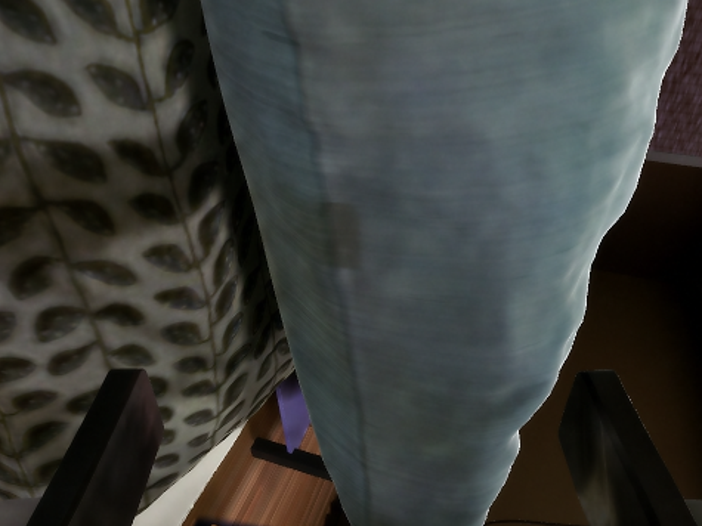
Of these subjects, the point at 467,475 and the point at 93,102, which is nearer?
the point at 93,102

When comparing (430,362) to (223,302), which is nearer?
(430,362)

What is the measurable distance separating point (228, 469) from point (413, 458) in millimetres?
1689

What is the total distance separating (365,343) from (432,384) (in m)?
0.026

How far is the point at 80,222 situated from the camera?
179 millimetres

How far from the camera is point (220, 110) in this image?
204 millimetres

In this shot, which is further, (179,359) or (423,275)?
(179,359)

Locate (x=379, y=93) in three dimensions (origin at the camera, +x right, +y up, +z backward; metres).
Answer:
(0.007, 0.040, -0.127)

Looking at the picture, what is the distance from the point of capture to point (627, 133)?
0.153m

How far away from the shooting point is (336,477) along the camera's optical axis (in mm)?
226

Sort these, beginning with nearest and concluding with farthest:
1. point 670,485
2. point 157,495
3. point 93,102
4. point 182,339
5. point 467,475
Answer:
point 670,485, point 93,102, point 467,475, point 182,339, point 157,495

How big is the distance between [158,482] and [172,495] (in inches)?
9.01

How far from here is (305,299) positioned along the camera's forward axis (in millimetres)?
195

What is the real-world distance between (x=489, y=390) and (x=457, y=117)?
94 millimetres

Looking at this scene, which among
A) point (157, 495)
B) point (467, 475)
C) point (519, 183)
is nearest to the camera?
point (519, 183)

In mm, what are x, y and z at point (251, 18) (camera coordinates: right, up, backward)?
(-24, 59, -131)

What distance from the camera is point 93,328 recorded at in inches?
7.84

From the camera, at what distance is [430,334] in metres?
0.172

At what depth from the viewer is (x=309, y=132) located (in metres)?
0.143

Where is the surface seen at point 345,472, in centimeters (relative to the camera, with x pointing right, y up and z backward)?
(-0.2, -8.5, -22.1)

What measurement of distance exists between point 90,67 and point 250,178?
56mm

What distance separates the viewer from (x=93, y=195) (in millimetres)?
176

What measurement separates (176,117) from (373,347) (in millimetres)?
103
